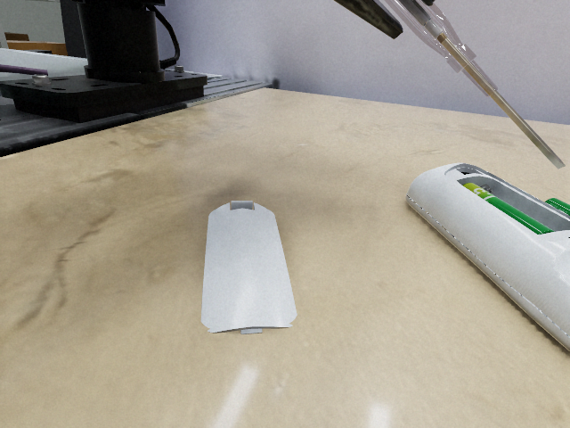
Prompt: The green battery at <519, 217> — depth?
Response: 12.1 centimetres

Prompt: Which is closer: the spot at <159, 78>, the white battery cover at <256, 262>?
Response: the white battery cover at <256, 262>

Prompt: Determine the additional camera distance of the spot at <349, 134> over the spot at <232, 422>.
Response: 22.9 centimetres

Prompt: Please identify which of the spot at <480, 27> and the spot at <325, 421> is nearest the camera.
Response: the spot at <325, 421>

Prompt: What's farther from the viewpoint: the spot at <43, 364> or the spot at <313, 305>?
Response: the spot at <313, 305>

